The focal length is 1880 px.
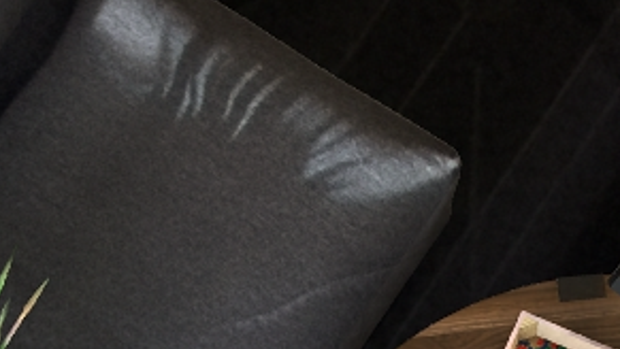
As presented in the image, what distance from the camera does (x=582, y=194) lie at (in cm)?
315.2

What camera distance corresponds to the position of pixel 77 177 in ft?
9.055

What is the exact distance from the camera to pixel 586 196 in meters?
3.150

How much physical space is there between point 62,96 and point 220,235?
326 mm

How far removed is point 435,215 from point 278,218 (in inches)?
10.01

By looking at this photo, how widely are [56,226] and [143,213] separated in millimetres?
129

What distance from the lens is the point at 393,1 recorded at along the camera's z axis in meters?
3.288

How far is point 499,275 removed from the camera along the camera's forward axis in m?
3.117

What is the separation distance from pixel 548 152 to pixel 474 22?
0.881 feet

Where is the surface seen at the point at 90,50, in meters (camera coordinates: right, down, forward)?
(-0.331, -0.188, 2.839)

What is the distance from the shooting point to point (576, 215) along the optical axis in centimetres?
314.0

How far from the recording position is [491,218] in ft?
10.332

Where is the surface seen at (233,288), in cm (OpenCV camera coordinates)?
(-11.0, 16.4, 270.2)

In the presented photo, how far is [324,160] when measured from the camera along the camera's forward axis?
2.768 metres

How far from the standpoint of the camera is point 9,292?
8.888 feet

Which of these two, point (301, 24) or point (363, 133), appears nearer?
point (363, 133)

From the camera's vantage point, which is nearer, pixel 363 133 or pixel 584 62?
pixel 363 133

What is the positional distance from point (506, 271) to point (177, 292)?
66.4cm

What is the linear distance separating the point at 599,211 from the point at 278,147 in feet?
2.140

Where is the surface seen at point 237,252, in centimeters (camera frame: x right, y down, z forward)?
(-10.5, 11.2, 271.7)
